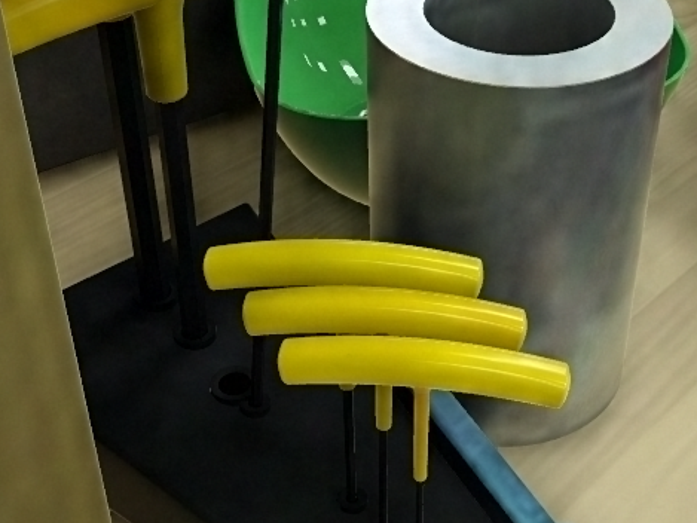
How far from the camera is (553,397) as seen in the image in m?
0.322

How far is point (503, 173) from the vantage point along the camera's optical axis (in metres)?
0.377

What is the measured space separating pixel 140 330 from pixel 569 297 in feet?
0.509

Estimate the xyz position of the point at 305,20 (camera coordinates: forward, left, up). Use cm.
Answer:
(63.5, 2.3, 12.7)

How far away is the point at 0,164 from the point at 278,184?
41.3 centimetres

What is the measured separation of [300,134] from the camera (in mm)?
496

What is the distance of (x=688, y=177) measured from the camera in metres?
0.588

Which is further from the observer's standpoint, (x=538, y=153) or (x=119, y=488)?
(x=119, y=488)

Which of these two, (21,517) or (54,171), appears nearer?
(21,517)

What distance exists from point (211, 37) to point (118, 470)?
27.1 cm

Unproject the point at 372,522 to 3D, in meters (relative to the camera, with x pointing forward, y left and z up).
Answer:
(0.398, -0.008, -0.085)

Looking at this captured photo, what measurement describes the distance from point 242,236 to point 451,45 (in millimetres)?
142

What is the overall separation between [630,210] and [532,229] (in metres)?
0.040

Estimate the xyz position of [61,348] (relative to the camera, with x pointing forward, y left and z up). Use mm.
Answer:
(205, 47, -14)

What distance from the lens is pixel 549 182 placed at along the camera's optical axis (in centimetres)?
37.8

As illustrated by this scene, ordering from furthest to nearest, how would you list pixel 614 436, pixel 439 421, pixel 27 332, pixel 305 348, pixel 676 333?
pixel 676 333 > pixel 614 436 > pixel 439 421 > pixel 305 348 > pixel 27 332

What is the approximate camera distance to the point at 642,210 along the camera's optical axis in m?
0.417

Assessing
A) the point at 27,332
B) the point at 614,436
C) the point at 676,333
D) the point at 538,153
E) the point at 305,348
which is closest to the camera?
the point at 27,332

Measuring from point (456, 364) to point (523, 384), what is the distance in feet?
0.061

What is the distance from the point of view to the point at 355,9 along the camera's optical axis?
2.110ft

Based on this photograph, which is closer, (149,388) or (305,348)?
(305,348)

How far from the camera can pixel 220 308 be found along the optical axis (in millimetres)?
457

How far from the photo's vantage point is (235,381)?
432 millimetres
